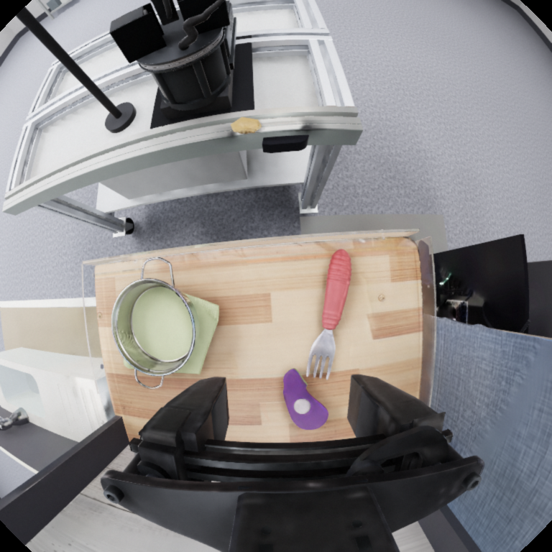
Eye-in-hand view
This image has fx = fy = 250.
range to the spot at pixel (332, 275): 23.8 cm
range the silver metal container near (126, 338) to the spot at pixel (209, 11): 31.9 cm
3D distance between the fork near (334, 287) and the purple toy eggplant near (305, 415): 13.3 cm
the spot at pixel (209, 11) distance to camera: 11.9 cm
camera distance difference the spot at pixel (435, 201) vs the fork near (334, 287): 52.5 cm
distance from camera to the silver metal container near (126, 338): 23.1 cm
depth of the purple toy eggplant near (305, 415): 23.0 cm
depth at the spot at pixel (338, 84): 26.3 cm
